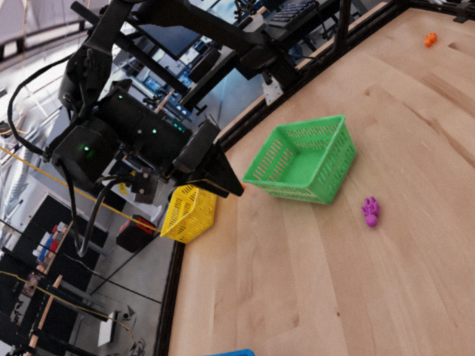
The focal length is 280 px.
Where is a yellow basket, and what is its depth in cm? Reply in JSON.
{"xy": [198, 220], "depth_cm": 53.8}
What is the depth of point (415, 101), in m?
0.321
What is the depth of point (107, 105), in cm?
28.8
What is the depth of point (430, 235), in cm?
22.3
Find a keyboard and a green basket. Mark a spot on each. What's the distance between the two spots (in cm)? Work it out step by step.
Keyboard: pixel (284, 23), depth ≈ 84.7 cm
Green basket: pixel (323, 180), depth ≈ 32.4 cm
Offset across the image ≈ 64.0 cm
Depth offset = 84.7 − 32.4 = 52.3 cm
Total distance = √(offset across the image² + depth offset²) = √(64.0² + 52.3²) = 82.7 cm
